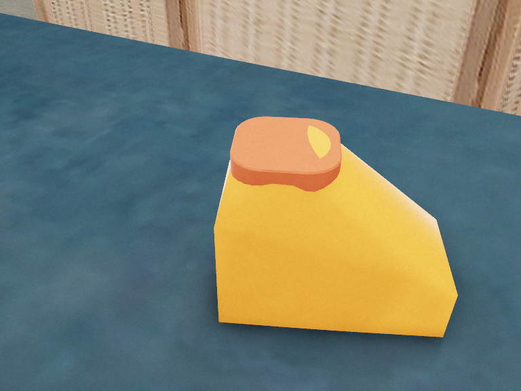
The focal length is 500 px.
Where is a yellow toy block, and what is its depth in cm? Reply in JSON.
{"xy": [306, 244], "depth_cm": 12.4}
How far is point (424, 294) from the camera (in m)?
0.13
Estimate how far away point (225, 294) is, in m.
0.14
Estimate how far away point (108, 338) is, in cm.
13.9
